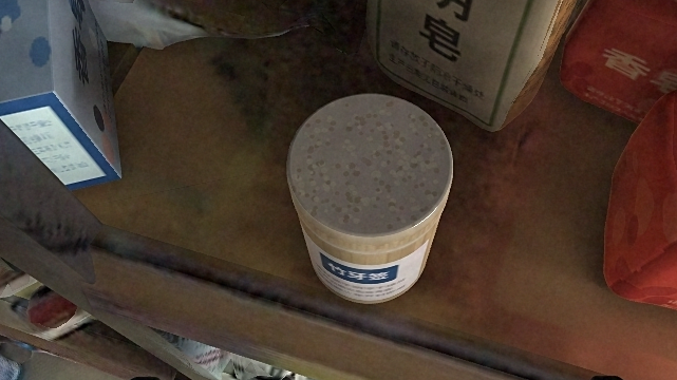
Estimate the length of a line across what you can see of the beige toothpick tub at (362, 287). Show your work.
True span ~ 4.0 cm
Opposite edges: (310, 258), (426, 260)
Span in the image = sqrt((426 - 310)**2 + (260 - 258)**2) = 116 px
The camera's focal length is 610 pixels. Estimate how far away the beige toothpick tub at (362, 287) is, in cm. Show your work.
Distance from the camera = focal length * true span / span in the image = 610 * 4.0 / 116 = 21.0 cm
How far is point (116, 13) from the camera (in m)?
0.26
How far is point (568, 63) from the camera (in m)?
0.25
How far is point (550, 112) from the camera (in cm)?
26.4
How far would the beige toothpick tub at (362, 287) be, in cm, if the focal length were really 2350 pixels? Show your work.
Distance from the camera = focal length * true span / span in the image = 2350 * 4.0 / 116 = 81.0 cm
